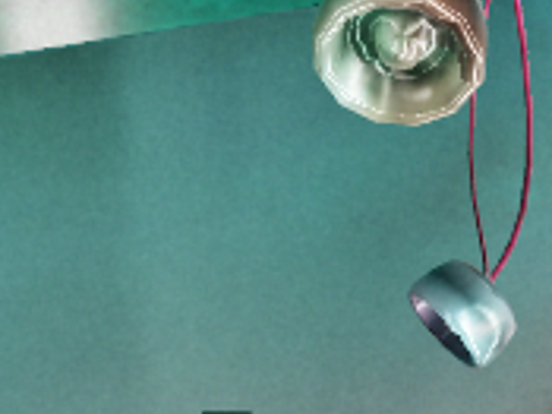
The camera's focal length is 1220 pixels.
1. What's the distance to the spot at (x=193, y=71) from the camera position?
Depth: 4.6 inches.
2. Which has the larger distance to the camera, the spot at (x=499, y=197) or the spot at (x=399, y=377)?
The spot at (x=399, y=377) is further away.
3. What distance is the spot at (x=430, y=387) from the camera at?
That's 7.4 inches.
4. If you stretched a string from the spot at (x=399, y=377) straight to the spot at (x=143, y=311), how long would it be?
It's about 2.0 inches.
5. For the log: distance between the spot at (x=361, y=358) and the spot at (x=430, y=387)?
Roughly 0.8 inches.
